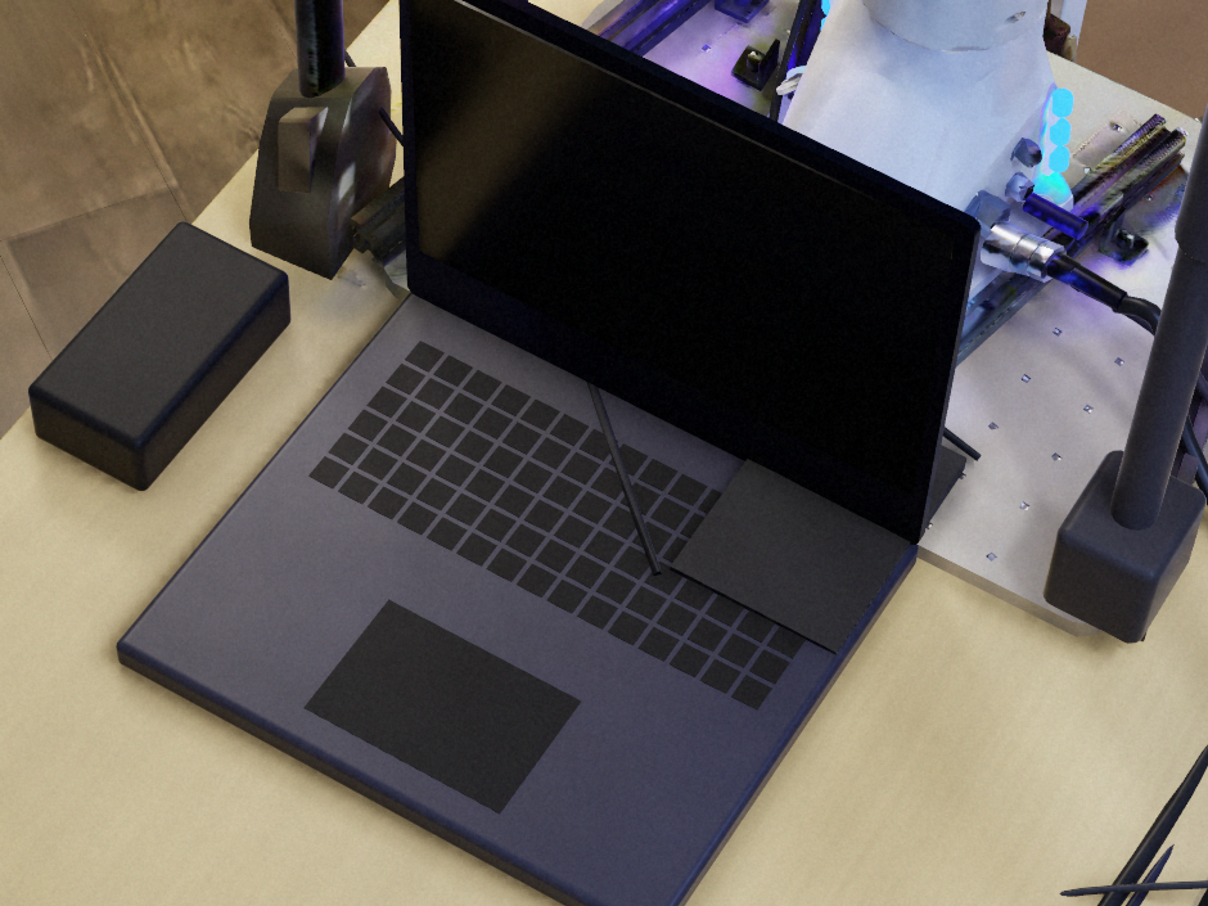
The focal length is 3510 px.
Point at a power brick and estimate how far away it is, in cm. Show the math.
Pixel: (186, 365)
Endpoints: (72, 456), (247, 253)
Apparent size = sqrt((247 - 72)**2 + (456 - 253)**2) = 268 px
Physical size ~ 15.0 cm
Depth = focal length * physical size / apparent size = 3510 * 15.0 / 268 = 196.5 cm
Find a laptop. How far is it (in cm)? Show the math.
Pixel: (701, 306)
Endpoints: (399, 816), (742, 105)
Apparent size = sqrt((742 - 399)**2 + (816 - 105)**2) = 789 px
Physical size ~ 40.5 cm
Depth = focal length * physical size / apparent size = 3510 * 40.5 / 789 = 180.2 cm
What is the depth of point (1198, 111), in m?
2.520
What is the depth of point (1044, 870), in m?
1.825
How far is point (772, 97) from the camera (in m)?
2.039
